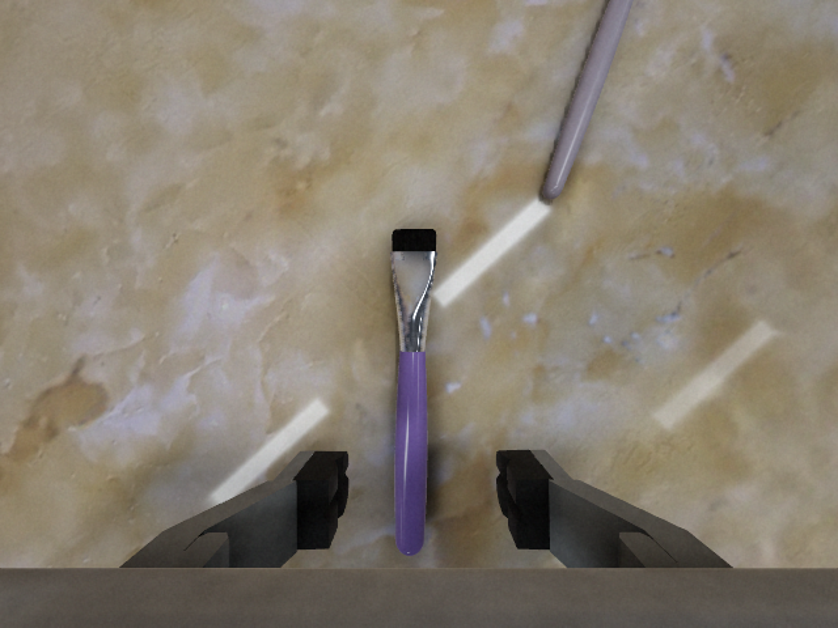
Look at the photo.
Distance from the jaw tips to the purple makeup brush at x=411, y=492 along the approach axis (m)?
0.021 meters
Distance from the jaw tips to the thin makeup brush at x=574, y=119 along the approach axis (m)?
0.027 meters
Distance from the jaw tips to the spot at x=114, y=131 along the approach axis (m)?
0.035 meters
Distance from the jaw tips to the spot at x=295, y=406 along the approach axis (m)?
0.036 meters
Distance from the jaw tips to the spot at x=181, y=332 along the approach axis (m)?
0.036 meters
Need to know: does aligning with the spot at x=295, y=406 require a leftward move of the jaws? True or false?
True
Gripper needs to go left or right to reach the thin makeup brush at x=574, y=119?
Right
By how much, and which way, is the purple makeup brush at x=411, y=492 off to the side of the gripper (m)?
0.004 meters left
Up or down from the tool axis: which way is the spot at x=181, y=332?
Up
